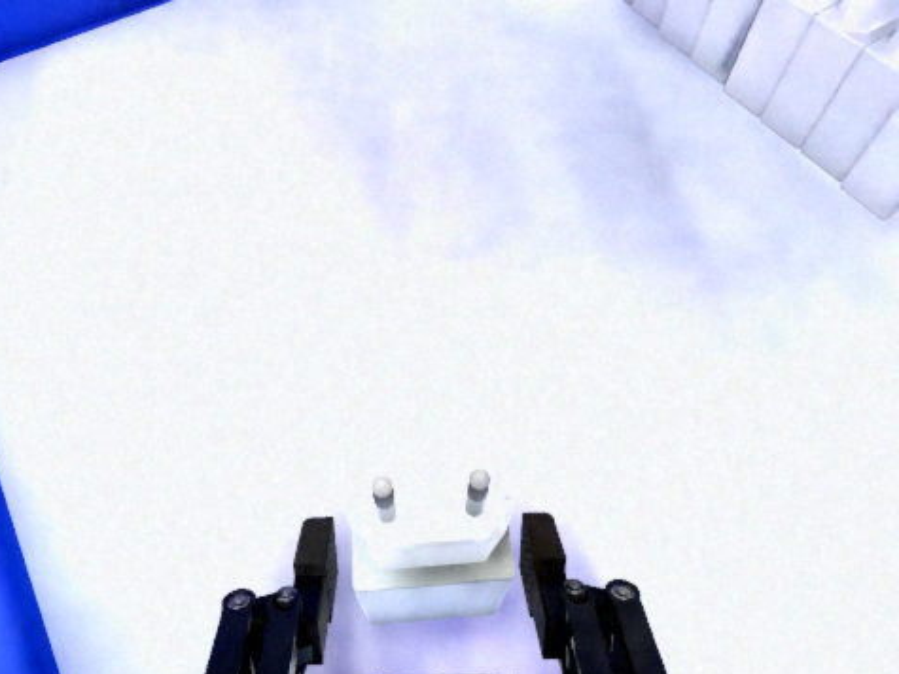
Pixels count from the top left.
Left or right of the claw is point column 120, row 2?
left
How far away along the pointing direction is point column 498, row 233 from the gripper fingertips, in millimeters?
123mm
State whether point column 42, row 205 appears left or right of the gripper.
left
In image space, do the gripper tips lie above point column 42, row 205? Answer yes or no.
no
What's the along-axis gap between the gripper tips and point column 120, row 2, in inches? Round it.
10in
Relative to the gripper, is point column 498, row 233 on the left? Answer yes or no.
no
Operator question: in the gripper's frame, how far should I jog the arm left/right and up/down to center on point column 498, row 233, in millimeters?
31mm to the right, 54mm up
